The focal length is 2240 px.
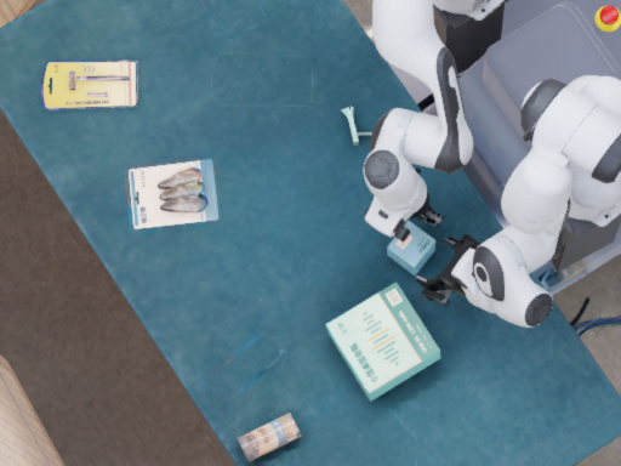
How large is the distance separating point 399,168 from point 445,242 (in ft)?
1.217

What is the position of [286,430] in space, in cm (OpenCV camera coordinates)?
(-4.6, 38.7, 438.6)

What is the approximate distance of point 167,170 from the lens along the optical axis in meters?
4.565

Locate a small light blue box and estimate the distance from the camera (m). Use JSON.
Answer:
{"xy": [420, 242], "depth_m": 4.422}

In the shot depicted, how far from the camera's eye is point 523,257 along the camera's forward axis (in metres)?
4.138

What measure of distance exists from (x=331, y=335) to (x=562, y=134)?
2.558ft

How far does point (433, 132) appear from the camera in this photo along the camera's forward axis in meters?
4.115

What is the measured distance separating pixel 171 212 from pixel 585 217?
2.742 ft

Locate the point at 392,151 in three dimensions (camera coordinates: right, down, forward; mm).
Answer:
(150, -150, 4099)

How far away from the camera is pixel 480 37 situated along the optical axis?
481.2 cm

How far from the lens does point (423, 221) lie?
440.2 cm

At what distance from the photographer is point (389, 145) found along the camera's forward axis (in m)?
4.110

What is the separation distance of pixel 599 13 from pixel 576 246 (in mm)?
618

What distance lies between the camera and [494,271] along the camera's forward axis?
4.125 m

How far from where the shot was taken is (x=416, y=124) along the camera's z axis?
413.2cm

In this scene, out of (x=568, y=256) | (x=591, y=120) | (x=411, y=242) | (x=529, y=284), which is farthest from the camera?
(x=568, y=256)

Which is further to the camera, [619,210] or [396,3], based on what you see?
[619,210]

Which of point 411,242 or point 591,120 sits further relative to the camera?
point 411,242

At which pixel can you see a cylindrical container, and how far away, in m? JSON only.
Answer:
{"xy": [275, 437], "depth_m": 4.384}
